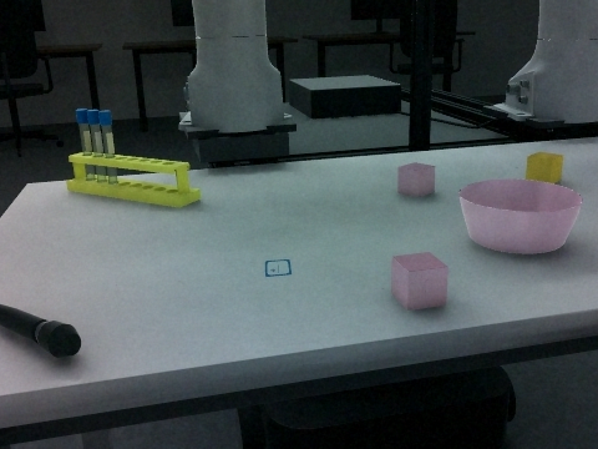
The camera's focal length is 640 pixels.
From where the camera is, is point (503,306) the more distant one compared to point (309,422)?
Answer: No
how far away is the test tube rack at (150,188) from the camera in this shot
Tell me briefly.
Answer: The camera is 841 mm from the test tube rack at (150,188).
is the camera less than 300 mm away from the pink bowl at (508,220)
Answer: No
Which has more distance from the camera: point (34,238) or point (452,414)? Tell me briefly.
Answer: Probably point (452,414).
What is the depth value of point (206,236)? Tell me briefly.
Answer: It's roughly 700 mm from the lens.
